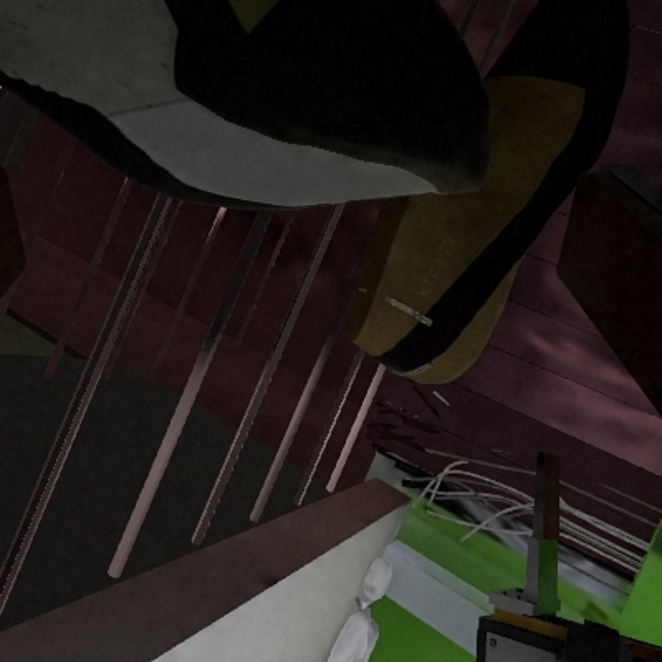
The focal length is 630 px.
in-plane offset from the tool axis to the small cloth wad = right: 62 mm, down: 348 mm
left-right and up-down from the tool axis to pixel (128, 512) = left: 85 mm, down: 235 mm
pixel (45, 23) horizontal side vs hand = left
depth at the small cloth wad = 424 mm
vertical aim offset for pixel (45, 23), gripper frame = up: 21 mm
